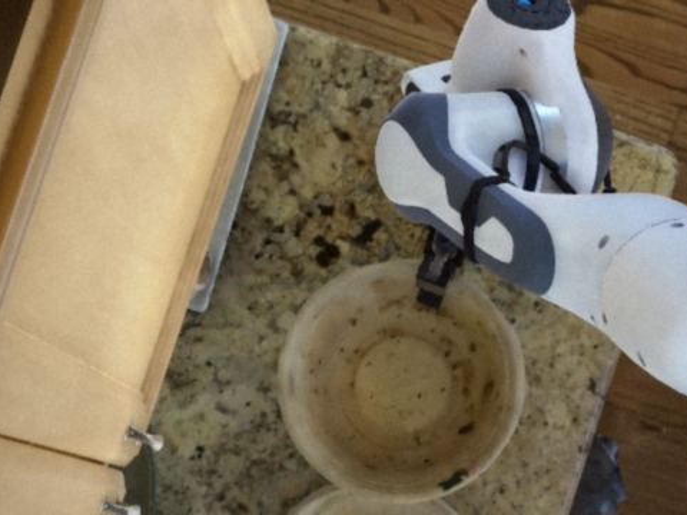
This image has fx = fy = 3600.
Q1. which one is more distant the spot at pixel (x=53, y=422) or the spot at pixel (x=231, y=354)
Reply in plain English.
A1. The spot at pixel (x=231, y=354).

Q2. I'd like the distance from the camera to the spot at pixel (x=259, y=442). Reply in plain English.
A2. That's 318 cm.

Q3. Tell me how far into the scene the spot at pixel (x=667, y=145) sits, measured from the camera. Reply in plain English.
A3. The camera is 410 cm from the spot at pixel (x=667, y=145).

Q4. How far do you reckon the beige bowl at (x=400, y=437) is from the spot at pixel (x=35, y=57)? Reply in plain English.
A4. 139 cm

Q5. How far off is the spot at pixel (x=47, y=389) from whoever took this picture? Reply in plain English.
A5. Approximately 202 cm.

Q6. Depth order question: does the beige bowl at (x=400, y=437) come after the spot at pixel (x=35, y=57) going away from the camera? Reply YES or NO.
A6. YES

Q7. What's the range from the camera to the spot at pixel (x=524, y=129)? Reply in plain English.
A7. I'd say 275 cm.

